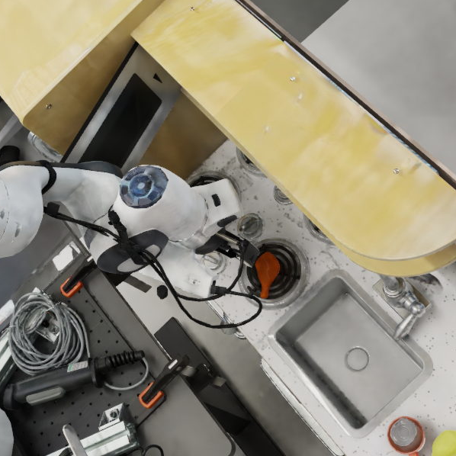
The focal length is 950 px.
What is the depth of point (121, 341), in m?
1.630
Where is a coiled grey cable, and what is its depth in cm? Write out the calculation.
Pixel: (63, 316)
Edges: (8, 340), (76, 320)
Size in pixels = √((76 - 8)² + (340 - 320)²) = 71 px
Actual size ≈ 12.5 cm
Depth = focal length × actual size / size in pixels = 950 × 12.5 / 71 = 167.3 cm
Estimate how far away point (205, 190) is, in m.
1.453
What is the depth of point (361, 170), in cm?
127.0
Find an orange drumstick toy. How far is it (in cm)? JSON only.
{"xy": [267, 266], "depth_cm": 169.4}
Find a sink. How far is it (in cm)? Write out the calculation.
Pixel: (323, 325)
Edges: (298, 300), (398, 406)
Size in pixels = √((398 - 298)² + (406 - 300)²) = 146 px
Actual size ≈ 25.1 cm
Depth = focal length × actual size / size in pixels = 950 × 25.1 / 146 = 163.3 cm
